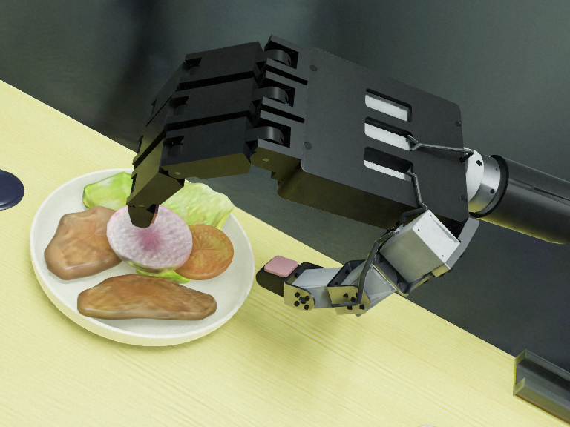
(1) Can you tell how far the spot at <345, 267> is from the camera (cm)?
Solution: 46.3 cm
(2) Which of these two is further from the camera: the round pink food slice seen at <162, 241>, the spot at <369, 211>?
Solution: the round pink food slice seen at <162, 241>
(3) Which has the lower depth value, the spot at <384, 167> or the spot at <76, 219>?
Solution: the spot at <384, 167>
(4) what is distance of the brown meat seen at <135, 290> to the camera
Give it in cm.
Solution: 54.2 cm
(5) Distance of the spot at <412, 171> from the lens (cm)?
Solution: 42.5 cm
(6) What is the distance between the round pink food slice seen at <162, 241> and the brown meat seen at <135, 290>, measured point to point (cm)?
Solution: 7.0 cm
